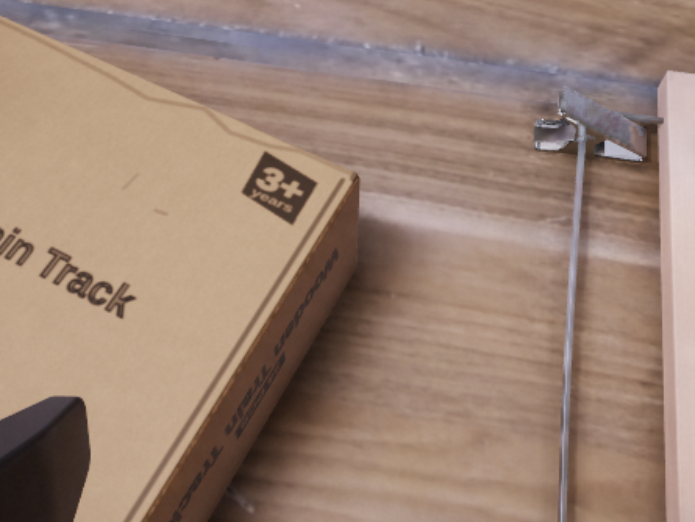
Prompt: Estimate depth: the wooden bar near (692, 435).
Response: 28.7 cm.

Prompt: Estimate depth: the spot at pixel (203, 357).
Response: 24.4 cm.

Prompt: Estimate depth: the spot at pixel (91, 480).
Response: 22.6 cm.

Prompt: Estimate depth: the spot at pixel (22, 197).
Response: 26.9 cm.

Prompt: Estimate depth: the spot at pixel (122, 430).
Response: 23.3 cm.

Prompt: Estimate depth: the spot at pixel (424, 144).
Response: 36.3 cm.

